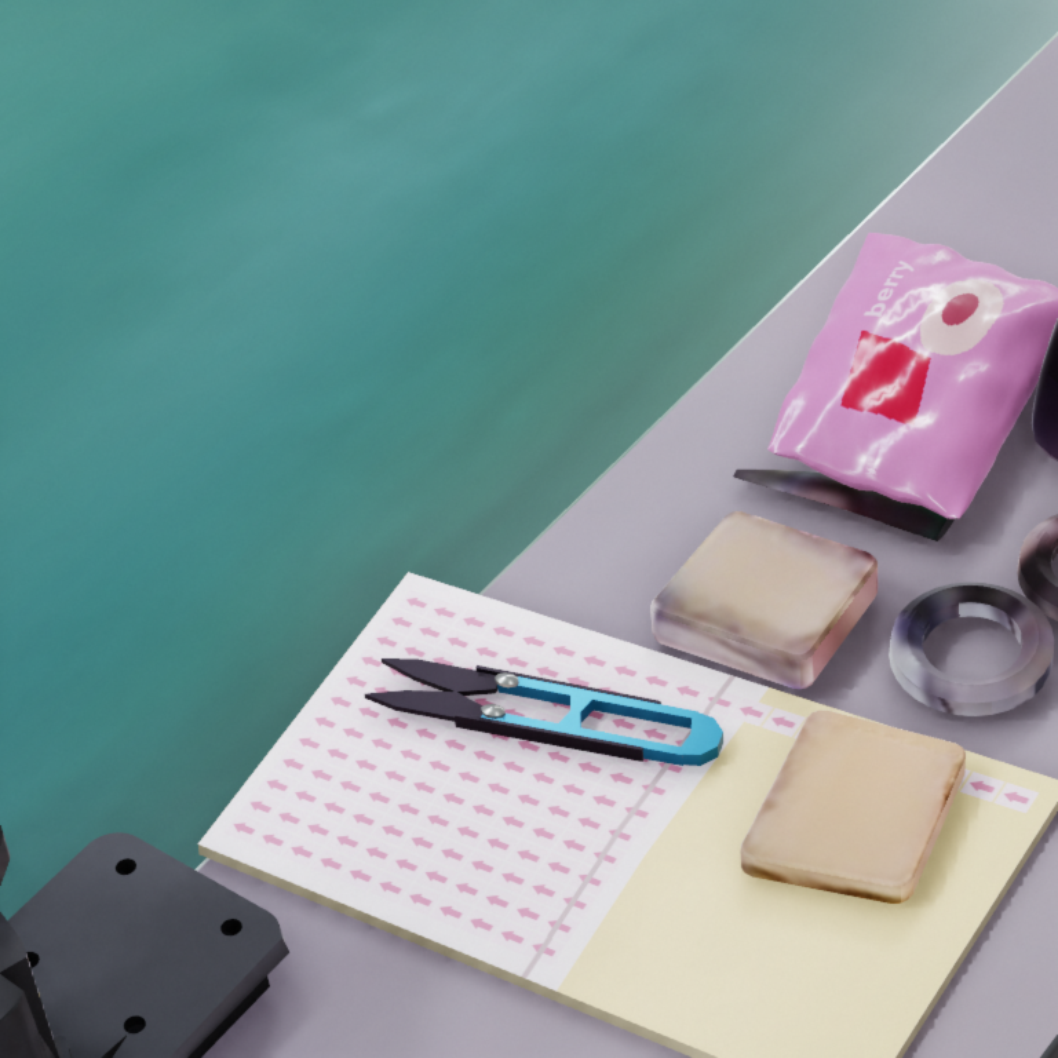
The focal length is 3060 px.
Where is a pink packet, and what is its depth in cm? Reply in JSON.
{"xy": [893, 339], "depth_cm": 98.2}
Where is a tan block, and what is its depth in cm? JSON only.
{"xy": [750, 612], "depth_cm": 92.3}
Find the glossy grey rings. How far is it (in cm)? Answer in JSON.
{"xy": [930, 682], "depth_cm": 90.4}
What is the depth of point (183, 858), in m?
0.923
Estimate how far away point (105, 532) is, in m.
1.031
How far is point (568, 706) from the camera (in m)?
0.916
